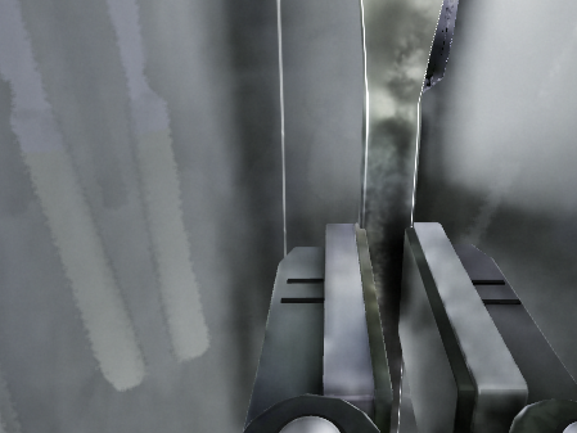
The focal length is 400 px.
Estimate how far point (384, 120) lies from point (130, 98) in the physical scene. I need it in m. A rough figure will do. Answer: Around 0.04 metres
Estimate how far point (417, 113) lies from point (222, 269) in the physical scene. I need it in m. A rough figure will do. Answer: Around 0.07 metres
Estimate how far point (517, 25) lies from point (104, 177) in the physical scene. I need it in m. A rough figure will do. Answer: Around 0.09 metres
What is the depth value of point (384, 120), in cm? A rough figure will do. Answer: Around 6 centimetres
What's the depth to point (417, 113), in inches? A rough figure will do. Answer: Around 2 inches
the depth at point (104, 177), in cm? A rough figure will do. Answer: Around 6 centimetres
